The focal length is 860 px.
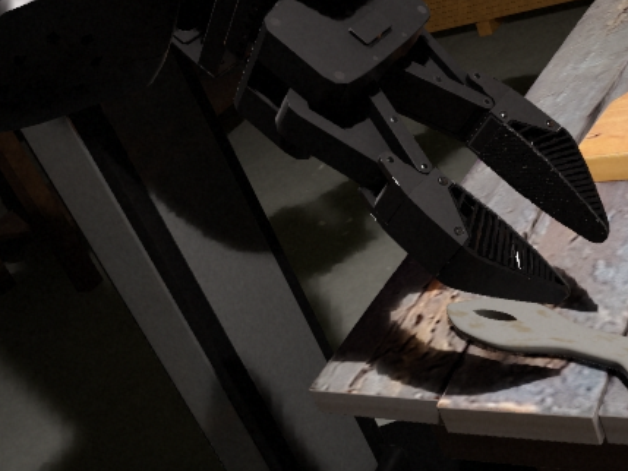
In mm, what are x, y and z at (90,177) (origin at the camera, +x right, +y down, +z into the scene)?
(-196, -51, 771)

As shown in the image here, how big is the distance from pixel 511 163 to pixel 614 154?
0.153 metres

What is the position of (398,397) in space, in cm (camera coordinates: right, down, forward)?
(4.4, 8.2, 44.0)

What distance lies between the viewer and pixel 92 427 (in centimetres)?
218.5

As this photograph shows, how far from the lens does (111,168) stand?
755 millimetres

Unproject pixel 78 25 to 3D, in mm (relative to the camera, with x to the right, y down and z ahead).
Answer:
(-88, -79, 330)

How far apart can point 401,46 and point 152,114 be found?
455 millimetres

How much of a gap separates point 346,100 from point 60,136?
0.457m

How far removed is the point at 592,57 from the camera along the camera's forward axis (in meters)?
0.722

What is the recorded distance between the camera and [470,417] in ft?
1.352

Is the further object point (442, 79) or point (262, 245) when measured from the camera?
point (262, 245)

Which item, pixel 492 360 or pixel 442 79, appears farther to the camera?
pixel 492 360

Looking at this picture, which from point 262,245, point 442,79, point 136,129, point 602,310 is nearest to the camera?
point 442,79

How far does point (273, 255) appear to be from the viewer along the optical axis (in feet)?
2.975

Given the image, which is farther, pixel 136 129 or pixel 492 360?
pixel 136 129

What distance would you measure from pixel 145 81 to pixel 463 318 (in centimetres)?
20.3

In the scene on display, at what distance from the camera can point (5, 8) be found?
307 mm

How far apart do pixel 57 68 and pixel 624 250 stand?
0.305 m

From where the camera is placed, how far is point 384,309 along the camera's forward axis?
0.515 m

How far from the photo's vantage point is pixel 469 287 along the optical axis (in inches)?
14.16

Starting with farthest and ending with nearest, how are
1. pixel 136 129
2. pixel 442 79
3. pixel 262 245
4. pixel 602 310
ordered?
pixel 262 245, pixel 136 129, pixel 602 310, pixel 442 79

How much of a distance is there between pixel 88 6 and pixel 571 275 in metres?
0.284

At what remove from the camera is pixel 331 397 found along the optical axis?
471 millimetres
